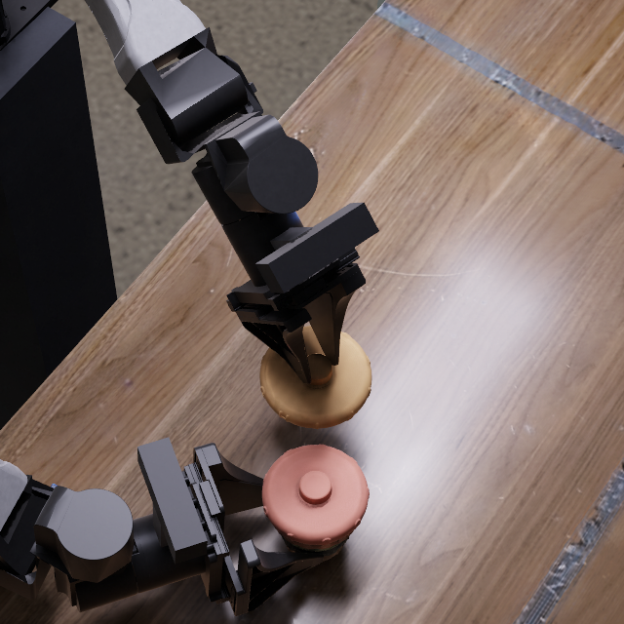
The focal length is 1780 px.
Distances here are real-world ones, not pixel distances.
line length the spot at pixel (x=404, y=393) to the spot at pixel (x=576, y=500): 0.18 meters.
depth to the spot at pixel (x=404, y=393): 1.57 meters.
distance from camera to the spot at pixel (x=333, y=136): 1.71 meters.
